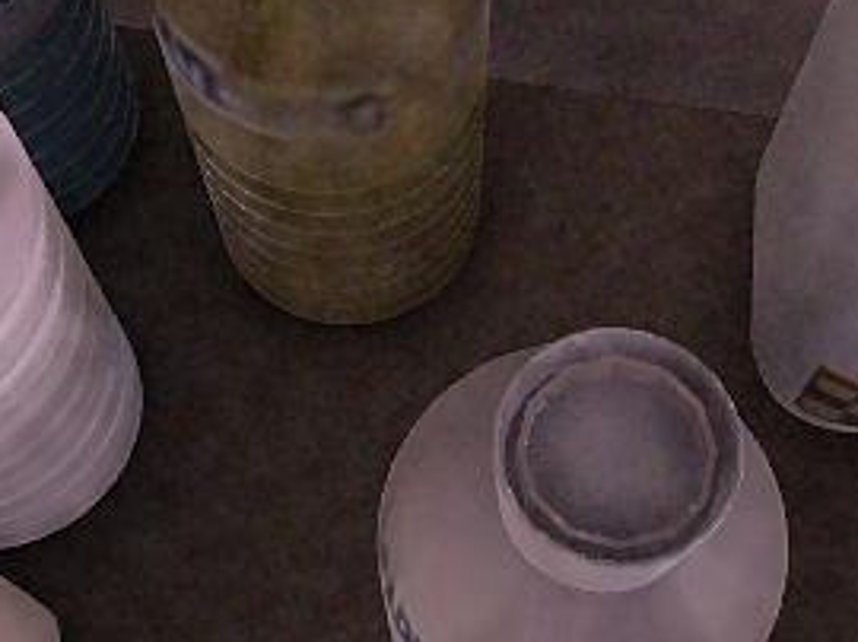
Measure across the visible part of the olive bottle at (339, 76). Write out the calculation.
True size ≈ 7.8 cm
Opposite edges: (177, 95), (485, 59)
Size in pixels = √((485 − 177)² + (95 − 59)²) = 310 px
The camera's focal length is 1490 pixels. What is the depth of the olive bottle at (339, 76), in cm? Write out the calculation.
Depth = focal length × true size / size in pixels = 1490 × 7.8 / 310 = 37.5 cm
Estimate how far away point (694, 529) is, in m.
0.26
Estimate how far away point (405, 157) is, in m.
0.38
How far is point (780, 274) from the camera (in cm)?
42.0
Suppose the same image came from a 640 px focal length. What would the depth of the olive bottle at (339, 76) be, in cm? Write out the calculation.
Depth = focal length × true size / size in pixels = 640 × 7.8 / 310 = 16.1 cm
